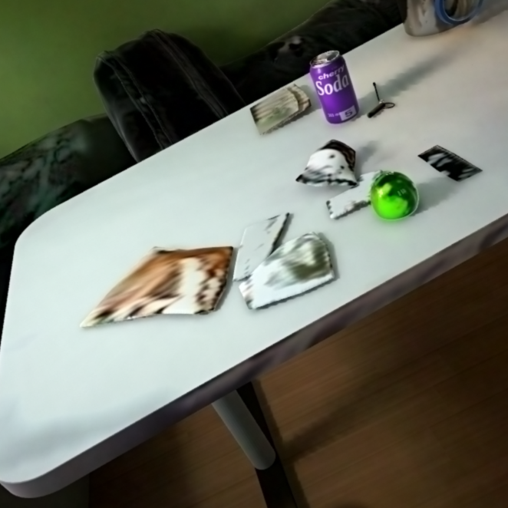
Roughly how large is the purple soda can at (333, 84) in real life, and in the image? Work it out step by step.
Actual span ~ 13.3 cm
Opposite edges: (323, 53), (346, 122)
Apparent span = sqrt((346 - 323)**2 + (122 - 53)**2) = 73 px
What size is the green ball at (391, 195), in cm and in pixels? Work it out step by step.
Actual span ~ 6.2 cm
Opposite edges: (370, 200), (417, 190)
Apparent span = sqrt((417 - 370)**2 + (200 - 190)**2) = 48 px
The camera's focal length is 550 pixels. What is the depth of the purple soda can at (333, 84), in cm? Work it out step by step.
Depth = focal length * actual span / apparent span = 550 * 13.3 / 73 = 100.2 cm
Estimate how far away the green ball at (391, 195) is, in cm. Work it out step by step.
Depth = focal length * actual span / apparent span = 550 * 6.2 / 48 = 71.0 cm
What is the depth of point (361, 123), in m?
1.015
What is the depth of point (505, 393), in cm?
129.2
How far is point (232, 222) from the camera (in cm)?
92.6
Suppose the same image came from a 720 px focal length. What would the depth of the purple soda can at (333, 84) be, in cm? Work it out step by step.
Depth = focal length * actual span / apparent span = 720 * 13.3 / 73 = 131.2 cm
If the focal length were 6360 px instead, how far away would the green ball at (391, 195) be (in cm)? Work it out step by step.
Depth = focal length * actual span / apparent span = 6360 * 6.2 / 48 = 821.5 cm
